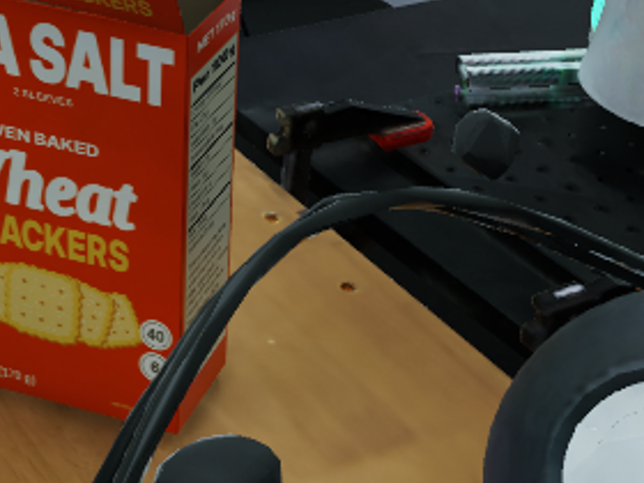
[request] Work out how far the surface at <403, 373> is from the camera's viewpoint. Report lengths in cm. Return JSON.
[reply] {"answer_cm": 81.7}
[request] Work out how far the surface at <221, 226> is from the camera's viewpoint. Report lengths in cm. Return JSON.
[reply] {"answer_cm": 75.3}
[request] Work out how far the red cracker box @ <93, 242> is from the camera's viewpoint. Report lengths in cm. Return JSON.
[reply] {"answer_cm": 72.3}
